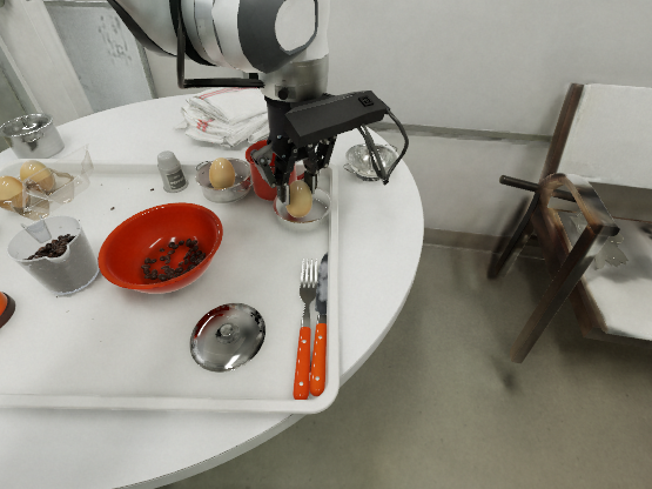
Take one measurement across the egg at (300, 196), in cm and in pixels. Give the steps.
Real size ≈ 5.8 cm
Edges: (296, 217), (304, 182)
Size in pixels = √((304 − 296)² + (217 − 182)²) = 36 px
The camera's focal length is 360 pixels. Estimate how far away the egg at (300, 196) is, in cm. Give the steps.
Distance from the camera = focal length × real size / size in pixels = 360 × 5.8 / 36 = 58.0 cm
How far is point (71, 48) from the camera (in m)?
1.231
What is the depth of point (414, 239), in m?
0.585
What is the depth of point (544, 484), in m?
0.921
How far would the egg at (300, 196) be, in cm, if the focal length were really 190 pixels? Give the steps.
Distance from the camera = focal length × real size / size in pixels = 190 × 5.8 / 36 = 30.6 cm
